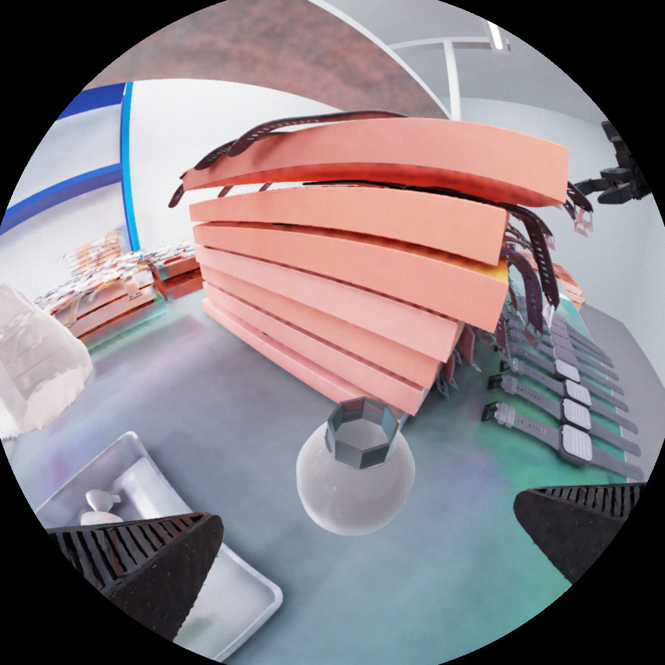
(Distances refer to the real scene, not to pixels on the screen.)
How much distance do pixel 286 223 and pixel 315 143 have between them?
0.195ft

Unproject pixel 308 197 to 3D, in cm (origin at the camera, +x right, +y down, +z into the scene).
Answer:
(-1.4, -8.2, 12.9)

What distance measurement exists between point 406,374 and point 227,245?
0.202 meters

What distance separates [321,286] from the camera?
0.158 m

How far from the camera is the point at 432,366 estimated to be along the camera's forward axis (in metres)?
0.133

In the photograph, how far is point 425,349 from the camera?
125 mm

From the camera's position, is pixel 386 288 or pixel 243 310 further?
pixel 243 310

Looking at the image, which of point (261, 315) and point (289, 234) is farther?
point (261, 315)

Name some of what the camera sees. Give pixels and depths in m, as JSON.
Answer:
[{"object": "tray", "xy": [375, 210], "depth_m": 0.107}, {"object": "watch", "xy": [578, 448], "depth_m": 0.112}, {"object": "watches", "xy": [549, 289], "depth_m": 0.103}, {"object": "bottle", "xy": [362, 460], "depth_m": 0.083}]

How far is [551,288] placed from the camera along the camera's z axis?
100 mm

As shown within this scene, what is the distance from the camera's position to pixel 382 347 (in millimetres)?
153

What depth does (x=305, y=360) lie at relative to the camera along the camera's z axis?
0.220 metres

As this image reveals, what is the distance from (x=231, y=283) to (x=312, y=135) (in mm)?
198

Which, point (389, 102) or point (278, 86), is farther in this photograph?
point (389, 102)

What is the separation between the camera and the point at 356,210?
4.48 inches

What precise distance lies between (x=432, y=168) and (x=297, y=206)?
87 millimetres

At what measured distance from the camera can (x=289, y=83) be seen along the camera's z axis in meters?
0.336

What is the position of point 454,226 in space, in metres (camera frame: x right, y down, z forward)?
(0.052, -0.045, 0.086)
